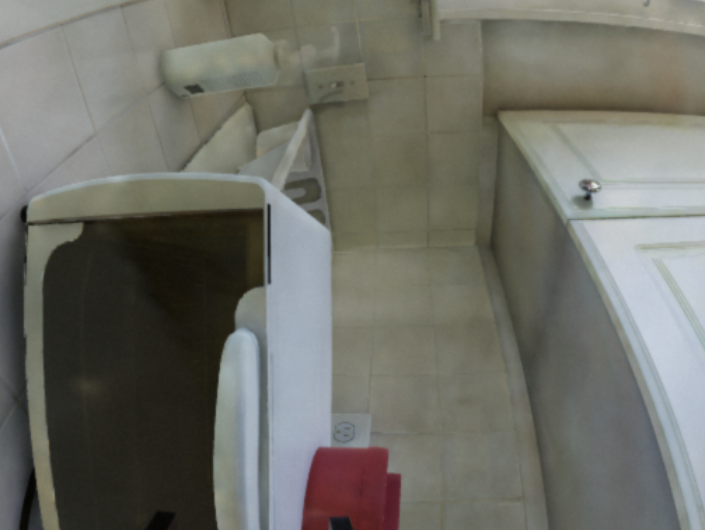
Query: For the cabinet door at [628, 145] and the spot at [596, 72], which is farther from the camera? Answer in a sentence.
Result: From the camera's viewpoint, the farther of the cabinet door at [628, 145] and the spot at [596, 72] is the spot at [596, 72].
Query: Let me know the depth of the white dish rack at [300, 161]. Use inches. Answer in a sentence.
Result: The range from the camera to the white dish rack at [300, 161] is 29.9 inches.
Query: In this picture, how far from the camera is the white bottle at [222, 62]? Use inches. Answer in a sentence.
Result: In camera coordinates, the white bottle at [222, 62] has a depth of 18.3 inches.
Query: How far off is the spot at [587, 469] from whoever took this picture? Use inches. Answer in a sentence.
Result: The spot at [587, 469] lies at roughly 16.1 inches from the camera.
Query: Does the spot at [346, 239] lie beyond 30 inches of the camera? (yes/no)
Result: Yes
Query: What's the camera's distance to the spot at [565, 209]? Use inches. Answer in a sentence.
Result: Seen from the camera, the spot at [565, 209] lies at a depth of 20.1 inches.
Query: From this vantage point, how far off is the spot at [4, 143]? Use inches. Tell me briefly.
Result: The spot at [4, 143] sits 9.7 inches from the camera.
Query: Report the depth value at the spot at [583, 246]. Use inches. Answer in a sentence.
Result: From the viewpoint of this photo, the spot at [583, 246] is 17.9 inches away.
